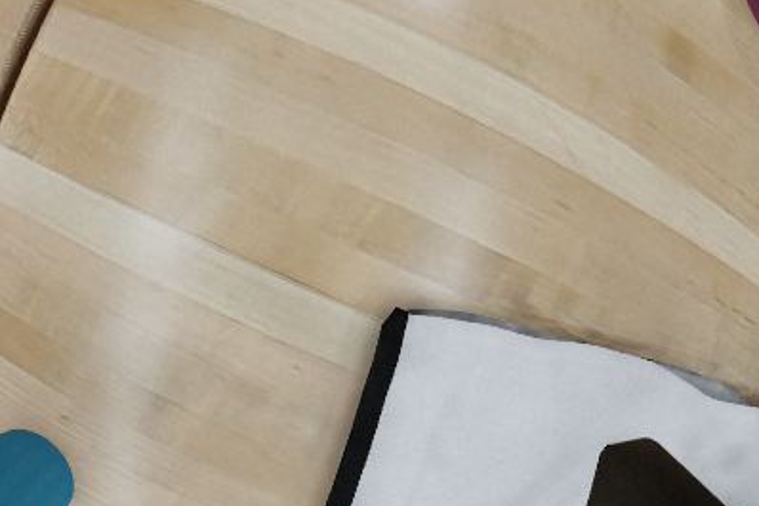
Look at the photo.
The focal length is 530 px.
Query: What vertical offset, in the gripper frame, lies between the spot at (x=60, y=29) and the gripper's approach axis (cm)?
Result: 10.5 cm up.
Query: Forward gap along the approach axis between gripper tips and the spot at (x=60, y=29) (cm)?
Result: 19.0 cm.
Query: With respect to the gripper, is the spot at (x=60, y=29) located on the left or on the right?
Result: Left.
Query: Robot, how far are your fingertips from the spot at (x=649, y=426) (cm)?
Result: 26.6 cm.
